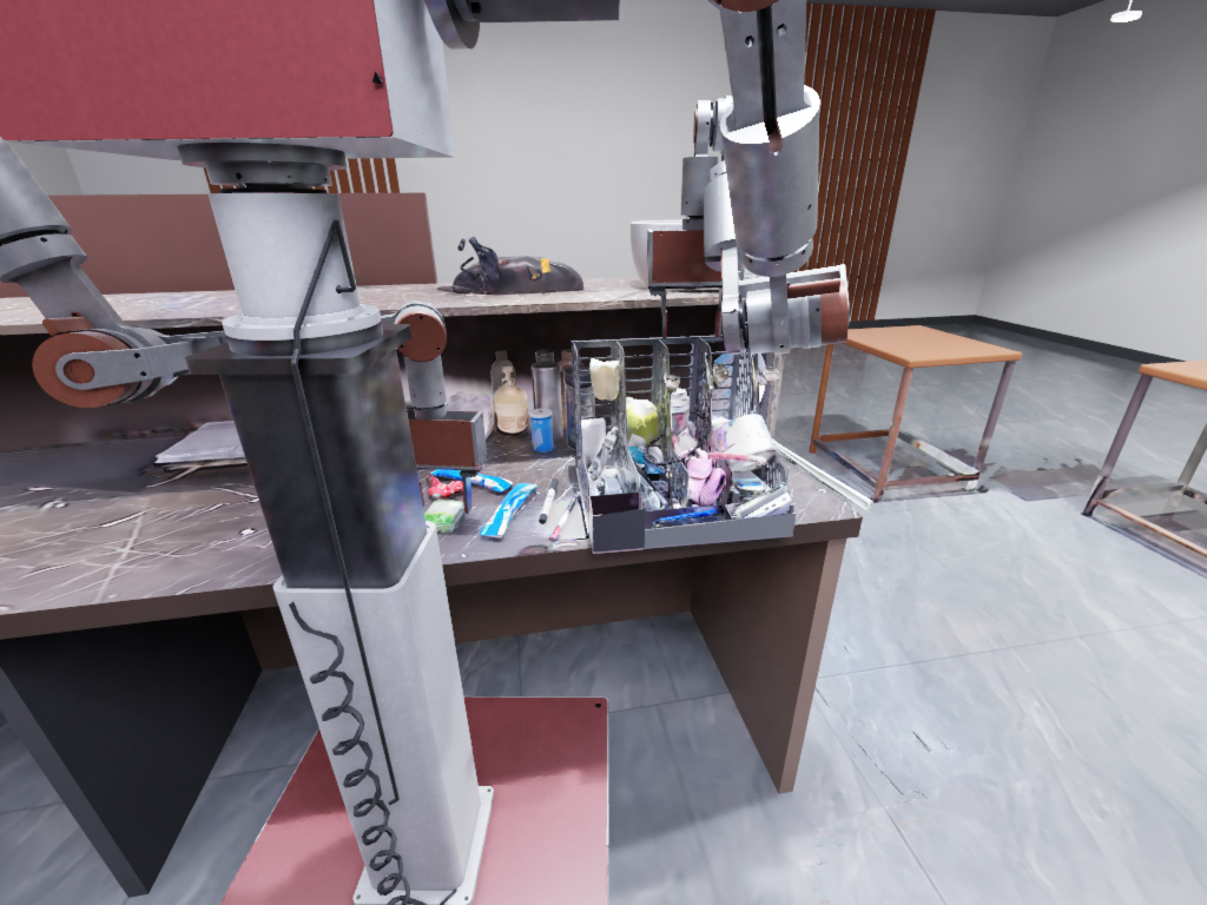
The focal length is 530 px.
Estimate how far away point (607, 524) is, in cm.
80.1
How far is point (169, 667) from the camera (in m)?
1.188
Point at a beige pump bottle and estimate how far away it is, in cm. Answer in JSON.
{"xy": [508, 403], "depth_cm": 120.6}
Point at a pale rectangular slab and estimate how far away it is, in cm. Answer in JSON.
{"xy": [223, 442], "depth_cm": 113.0}
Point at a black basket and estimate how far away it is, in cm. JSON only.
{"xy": [618, 482], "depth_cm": 102.6}
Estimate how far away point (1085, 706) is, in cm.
144.8
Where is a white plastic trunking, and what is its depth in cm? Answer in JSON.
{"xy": [849, 494], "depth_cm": 95.6}
